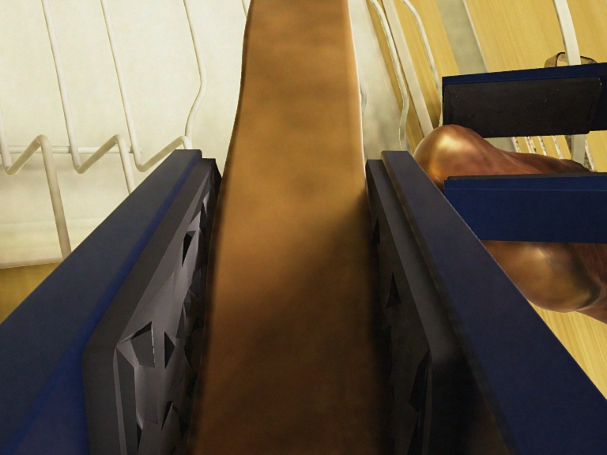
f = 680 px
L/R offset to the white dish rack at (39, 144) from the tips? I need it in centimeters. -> 8.3 centimeters left
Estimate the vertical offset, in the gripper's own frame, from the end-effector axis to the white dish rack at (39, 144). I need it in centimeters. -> 1.5 centimeters down
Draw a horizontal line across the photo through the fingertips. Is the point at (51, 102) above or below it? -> above
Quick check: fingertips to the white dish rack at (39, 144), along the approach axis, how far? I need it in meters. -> ~0.126 meters
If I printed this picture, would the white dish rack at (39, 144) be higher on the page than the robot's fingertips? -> yes
